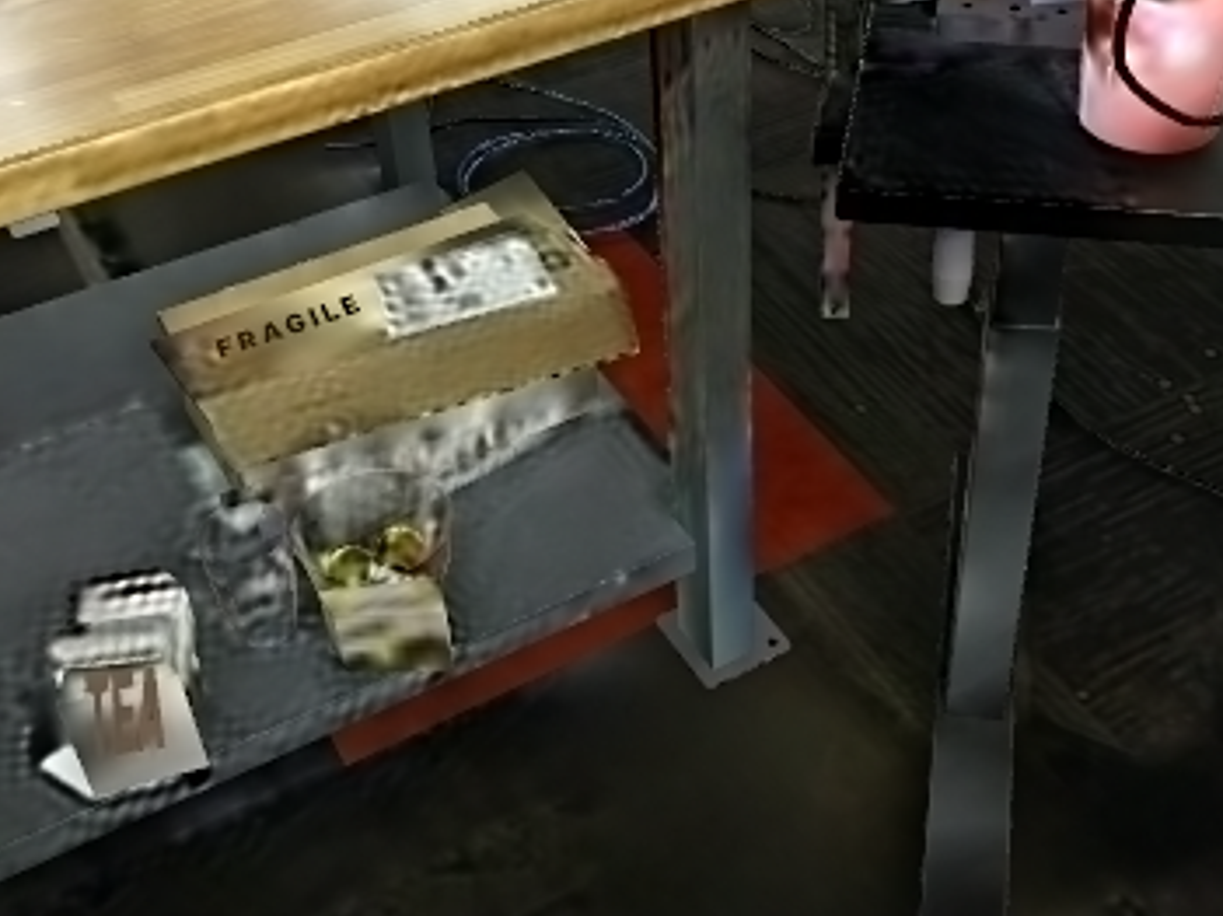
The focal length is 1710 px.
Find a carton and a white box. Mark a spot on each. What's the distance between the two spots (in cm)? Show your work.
Carton: pixel (298, 386), depth ≈ 148.8 cm
White box: pixel (117, 697), depth ≈ 125.3 cm
Offset in the image plane ≈ 24.4 cm
Depth offset = 148.8 - 125.3 = 23.5 cm
Total distance = sqrt(offset in the image plane^2 + depth offset^2) = sqrt(24.4^2 + 23.5^2) = 33.9 cm
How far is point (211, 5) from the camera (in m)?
1.019
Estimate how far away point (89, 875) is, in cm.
144.7
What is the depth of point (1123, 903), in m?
1.399
